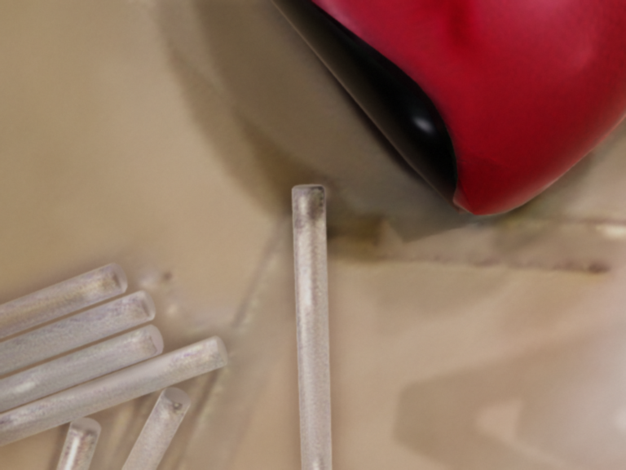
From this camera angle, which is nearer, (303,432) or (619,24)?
(619,24)

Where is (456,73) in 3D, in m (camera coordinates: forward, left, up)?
(0.089, -0.022, 0.025)

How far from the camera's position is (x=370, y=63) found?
0.318ft

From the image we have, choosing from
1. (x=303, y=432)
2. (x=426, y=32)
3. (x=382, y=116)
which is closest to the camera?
(x=426, y=32)

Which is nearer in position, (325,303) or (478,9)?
(478,9)

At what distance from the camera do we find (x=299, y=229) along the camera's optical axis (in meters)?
0.12

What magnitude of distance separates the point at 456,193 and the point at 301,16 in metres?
0.04

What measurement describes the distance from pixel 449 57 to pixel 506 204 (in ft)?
0.11

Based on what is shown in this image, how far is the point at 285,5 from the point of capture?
0.330ft

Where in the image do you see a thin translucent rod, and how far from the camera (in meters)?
[310, 210], 0.118 meters

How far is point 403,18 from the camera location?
0.09 meters

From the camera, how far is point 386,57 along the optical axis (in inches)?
3.61

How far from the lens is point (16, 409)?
130mm

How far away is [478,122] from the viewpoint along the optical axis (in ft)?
0.31

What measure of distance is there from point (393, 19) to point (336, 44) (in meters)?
0.01

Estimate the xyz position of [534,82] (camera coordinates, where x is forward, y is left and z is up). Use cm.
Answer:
(9.3, -3.5, 2.4)

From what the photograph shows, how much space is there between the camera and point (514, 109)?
94 millimetres
